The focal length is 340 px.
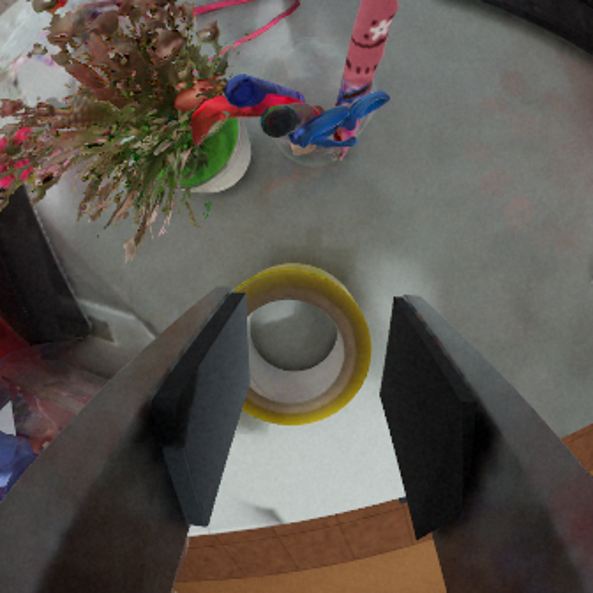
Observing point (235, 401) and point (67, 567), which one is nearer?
point (67, 567)

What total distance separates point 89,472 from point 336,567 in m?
1.886

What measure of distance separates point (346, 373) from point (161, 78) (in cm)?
21.3

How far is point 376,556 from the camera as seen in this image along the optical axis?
1308 mm

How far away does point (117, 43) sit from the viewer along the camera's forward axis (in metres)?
0.097

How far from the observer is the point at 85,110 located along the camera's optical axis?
11.9cm

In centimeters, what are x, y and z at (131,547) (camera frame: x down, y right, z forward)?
(2.3, -1.7, 2.4)

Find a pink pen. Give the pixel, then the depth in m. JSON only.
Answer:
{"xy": [375, 27], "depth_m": 0.136}

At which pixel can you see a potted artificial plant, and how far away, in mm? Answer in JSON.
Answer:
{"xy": [108, 120], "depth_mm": 132}

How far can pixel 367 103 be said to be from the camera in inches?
6.23

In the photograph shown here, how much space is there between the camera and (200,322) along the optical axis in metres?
0.053

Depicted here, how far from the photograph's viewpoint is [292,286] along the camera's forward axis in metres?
0.229

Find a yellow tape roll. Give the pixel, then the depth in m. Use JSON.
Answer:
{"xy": [300, 403], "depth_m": 0.243}

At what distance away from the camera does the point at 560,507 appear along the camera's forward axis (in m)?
0.017

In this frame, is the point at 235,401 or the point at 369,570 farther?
the point at 369,570

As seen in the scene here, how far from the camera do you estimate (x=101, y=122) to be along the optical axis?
12.9 centimetres

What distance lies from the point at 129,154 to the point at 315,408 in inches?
8.36

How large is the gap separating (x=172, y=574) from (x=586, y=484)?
1.88 inches

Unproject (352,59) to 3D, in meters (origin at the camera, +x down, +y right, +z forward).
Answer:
(-0.136, 0.028, 0.162)

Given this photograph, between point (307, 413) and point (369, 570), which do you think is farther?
point (369, 570)
